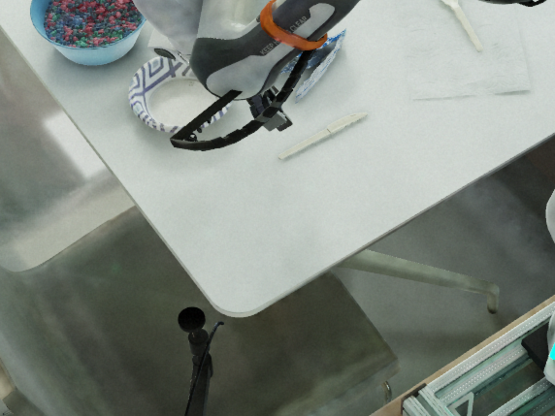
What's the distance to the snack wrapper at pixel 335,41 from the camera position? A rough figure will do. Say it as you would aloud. Two hundred six centimetres.
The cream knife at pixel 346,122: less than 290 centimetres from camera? Yes.
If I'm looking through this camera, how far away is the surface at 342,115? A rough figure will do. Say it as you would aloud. Two hundred one centimetres.
